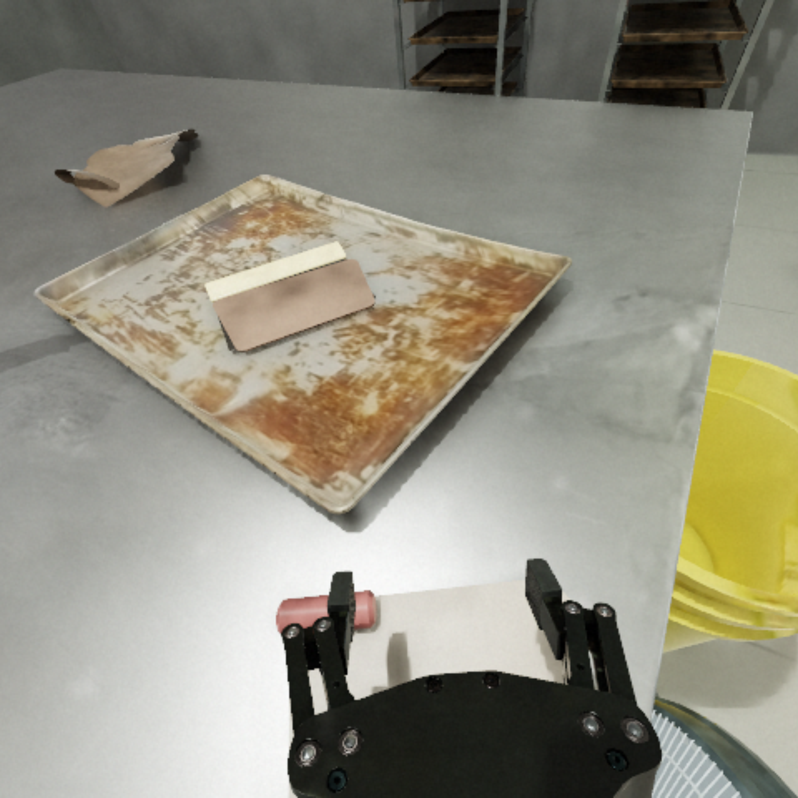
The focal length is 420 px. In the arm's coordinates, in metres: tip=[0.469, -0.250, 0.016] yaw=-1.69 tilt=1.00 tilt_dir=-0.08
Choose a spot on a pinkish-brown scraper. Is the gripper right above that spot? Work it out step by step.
Pinkish-brown scraper: at (278, 305)
Where the gripper would land: (444, 626)
Error right in the picture ≈ -0.129 m
Error up in the picture ≈ 0.294 m
Picture right, in the arm's axes = (cos(yaw), sin(yaw)) = (cos(-1.69), sin(-1.69)) = (-0.119, -0.993)
Picture up, in the arm's axes = (-sin(yaw), cos(yaw)) = (0.993, -0.119)
Move = error right · picture right + error up · picture up = -0.129 · (-0.119, -0.993) + 0.294 · (0.993, -0.119) = (0.307, 0.093) m
New position = tip + move = (0.469, -0.250) + (0.307, 0.093) = (0.776, -0.157) m
Distance to move = √(0.307² + 0.093²) = 0.321 m
Lined up (within 0.02 m)? 0.321 ≥ 0.02, so no
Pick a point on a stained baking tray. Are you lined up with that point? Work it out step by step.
Stained baking tray: at (344, 384)
Where the gripper would land: (444, 626)
Error right in the picture ≈ -0.060 m
Error up in the picture ≈ 0.183 m
Picture right, in the arm's axes = (cos(yaw), sin(yaw)) = (cos(-1.69), sin(-1.69)) = (-0.119, -0.993)
Picture up, in the arm's axes = (-sin(yaw), cos(yaw)) = (0.993, -0.119)
Move = error right · picture right + error up · picture up = -0.060 · (-0.119, -0.993) + 0.183 · (0.993, -0.119) = (0.189, 0.038) m
New position = tip + move = (0.469, -0.250) + (0.189, 0.038) = (0.658, -0.212) m
Distance to move = √(0.189² + 0.038²) = 0.193 m
Lined up (within 0.02 m)? 0.193 ≥ 0.02, so no
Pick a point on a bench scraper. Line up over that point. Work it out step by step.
Bench scraper: at (243, 283)
Where the gripper would land: (444, 626)
Error right in the picture ≈ -0.171 m
Error up in the picture ≈ 0.333 m
Picture right, in the arm's axes = (cos(yaw), sin(yaw)) = (cos(-1.69), sin(-1.69)) = (-0.119, -0.993)
Picture up, in the arm's axes = (-sin(yaw), cos(yaw)) = (0.993, -0.119)
Move = error right · picture right + error up · picture up = -0.171 · (-0.119, -0.993) + 0.333 · (0.993, -0.119) = (0.351, 0.130) m
New position = tip + move = (0.469, -0.250) + (0.351, 0.130) = (0.820, -0.120) m
Distance to move = √(0.351² + 0.130²) = 0.374 m
Lined up to begin with (within 0.02 m)? 0.374 ≥ 0.02, so no
